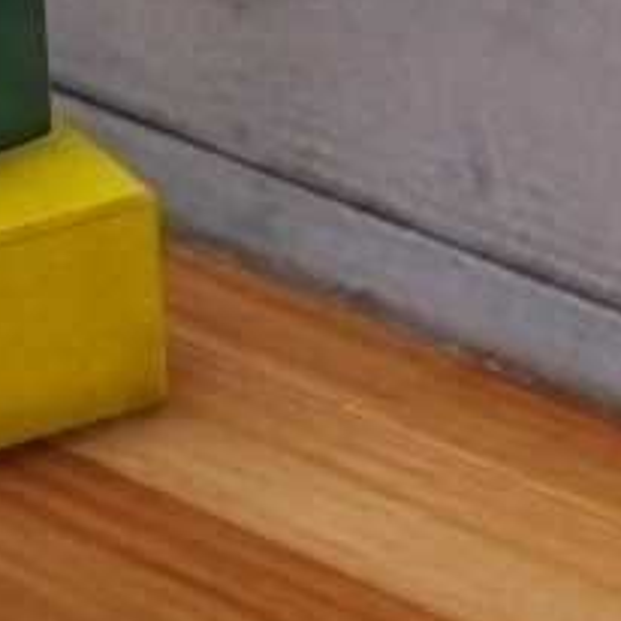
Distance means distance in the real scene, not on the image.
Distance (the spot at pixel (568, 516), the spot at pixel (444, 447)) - 2.2 cm
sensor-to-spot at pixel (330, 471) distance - 61.2 cm
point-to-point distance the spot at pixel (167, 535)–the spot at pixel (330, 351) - 4.7 cm
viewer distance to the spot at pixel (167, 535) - 60.0 cm
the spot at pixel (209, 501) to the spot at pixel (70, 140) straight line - 5.0 cm
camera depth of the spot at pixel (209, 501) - 60.7 cm
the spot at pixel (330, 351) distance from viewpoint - 63.8 cm
